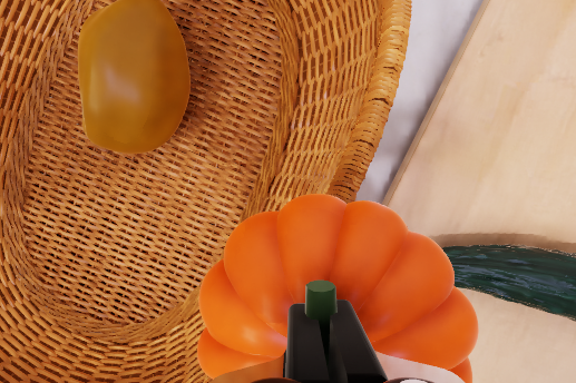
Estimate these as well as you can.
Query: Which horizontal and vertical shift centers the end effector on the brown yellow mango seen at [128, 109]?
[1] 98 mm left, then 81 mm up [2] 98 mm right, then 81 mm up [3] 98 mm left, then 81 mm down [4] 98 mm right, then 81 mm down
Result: 1
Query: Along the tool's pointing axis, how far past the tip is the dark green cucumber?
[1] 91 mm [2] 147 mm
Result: 1
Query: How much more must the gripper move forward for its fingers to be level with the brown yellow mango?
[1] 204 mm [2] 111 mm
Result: 2
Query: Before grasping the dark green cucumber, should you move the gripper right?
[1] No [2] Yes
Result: 2
